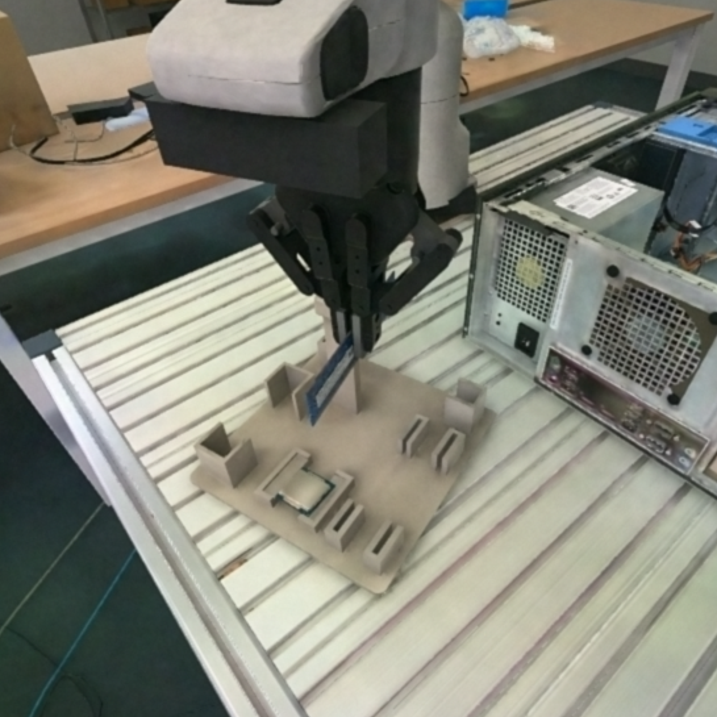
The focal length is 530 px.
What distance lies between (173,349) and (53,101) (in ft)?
4.246

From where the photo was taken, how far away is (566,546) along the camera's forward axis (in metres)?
0.419

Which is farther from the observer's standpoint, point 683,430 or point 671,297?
point 683,430

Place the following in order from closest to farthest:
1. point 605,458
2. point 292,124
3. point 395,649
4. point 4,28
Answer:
point 292,124 < point 395,649 < point 605,458 < point 4,28

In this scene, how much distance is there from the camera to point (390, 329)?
63.5cm

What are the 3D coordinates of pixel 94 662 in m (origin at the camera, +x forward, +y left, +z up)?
(1.124, 0.565, -0.651)

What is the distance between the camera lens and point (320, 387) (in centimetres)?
31.9

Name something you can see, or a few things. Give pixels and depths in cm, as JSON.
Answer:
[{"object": "silver processor chip", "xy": [294, 494], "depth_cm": 44.7}, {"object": "blue memory module", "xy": [315, 395], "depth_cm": 31.4}, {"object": "black power adapter", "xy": [103, 113], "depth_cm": 137.6}, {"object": "plastic bag", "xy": [492, 42], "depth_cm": 157.3}]

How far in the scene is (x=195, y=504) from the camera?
1.542ft

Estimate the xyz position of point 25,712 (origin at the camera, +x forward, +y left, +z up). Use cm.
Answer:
(106.1, 67.3, -71.6)

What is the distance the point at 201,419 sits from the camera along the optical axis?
558mm

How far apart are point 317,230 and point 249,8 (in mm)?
117

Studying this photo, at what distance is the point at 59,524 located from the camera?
138.3cm

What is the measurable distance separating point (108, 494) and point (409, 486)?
0.273 m

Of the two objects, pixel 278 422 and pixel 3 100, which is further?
pixel 3 100

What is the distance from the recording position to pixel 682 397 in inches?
16.61

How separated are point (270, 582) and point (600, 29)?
2.099 meters

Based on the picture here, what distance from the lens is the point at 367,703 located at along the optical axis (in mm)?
346
